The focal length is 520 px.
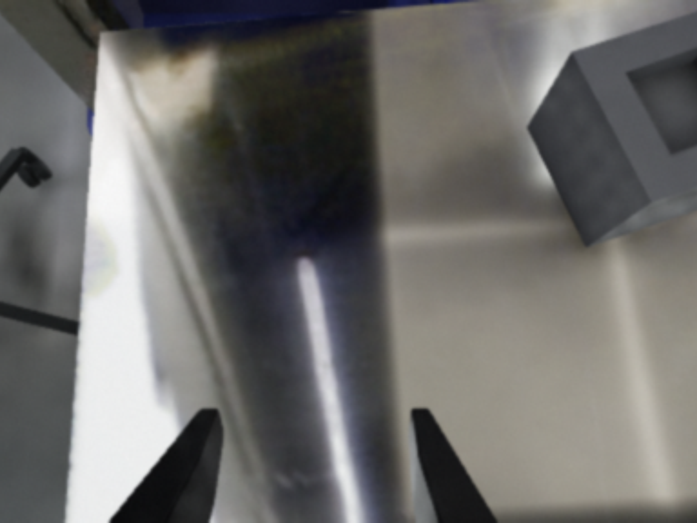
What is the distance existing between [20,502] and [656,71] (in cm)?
124.7

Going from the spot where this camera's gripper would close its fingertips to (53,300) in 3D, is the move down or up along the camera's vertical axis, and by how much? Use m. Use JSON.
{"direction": "down", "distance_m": 0.046}

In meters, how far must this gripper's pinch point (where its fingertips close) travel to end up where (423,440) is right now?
0.028

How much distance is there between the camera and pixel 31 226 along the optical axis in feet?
3.890

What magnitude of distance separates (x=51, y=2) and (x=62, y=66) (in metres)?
0.081

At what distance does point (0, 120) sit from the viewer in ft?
4.129

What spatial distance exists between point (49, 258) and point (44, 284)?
2.26 inches

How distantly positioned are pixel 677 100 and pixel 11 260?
1.281 metres

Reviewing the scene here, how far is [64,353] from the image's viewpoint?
3.638 ft

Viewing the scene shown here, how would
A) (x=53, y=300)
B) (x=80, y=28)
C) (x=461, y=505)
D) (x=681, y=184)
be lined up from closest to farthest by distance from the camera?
(x=461, y=505)
(x=681, y=184)
(x=80, y=28)
(x=53, y=300)

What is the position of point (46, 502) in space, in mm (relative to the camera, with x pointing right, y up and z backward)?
(-592, -472, -1034)

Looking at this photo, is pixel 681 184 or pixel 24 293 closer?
pixel 681 184

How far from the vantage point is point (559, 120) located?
0.307 metres

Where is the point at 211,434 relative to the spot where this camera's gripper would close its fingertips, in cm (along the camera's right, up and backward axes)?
(-2.2, 0.0, 0.9)

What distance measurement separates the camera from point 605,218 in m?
0.295

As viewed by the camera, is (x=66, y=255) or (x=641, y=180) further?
(x=66, y=255)

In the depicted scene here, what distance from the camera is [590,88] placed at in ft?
0.878

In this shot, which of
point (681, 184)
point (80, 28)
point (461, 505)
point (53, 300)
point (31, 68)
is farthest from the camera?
point (31, 68)

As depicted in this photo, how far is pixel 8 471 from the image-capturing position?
105.2 centimetres

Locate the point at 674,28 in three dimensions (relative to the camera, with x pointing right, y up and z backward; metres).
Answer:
(0.173, 0.123, -0.275)

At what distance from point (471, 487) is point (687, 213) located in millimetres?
309

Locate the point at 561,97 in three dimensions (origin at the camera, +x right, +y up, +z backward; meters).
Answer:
(0.122, 0.094, -0.297)

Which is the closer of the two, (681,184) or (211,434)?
(211,434)

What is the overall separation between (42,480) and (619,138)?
1.187 metres

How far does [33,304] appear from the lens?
1.139 metres

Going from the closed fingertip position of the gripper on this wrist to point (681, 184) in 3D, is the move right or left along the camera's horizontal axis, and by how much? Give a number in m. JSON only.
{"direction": "right", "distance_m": 0.170}

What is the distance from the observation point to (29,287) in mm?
1149
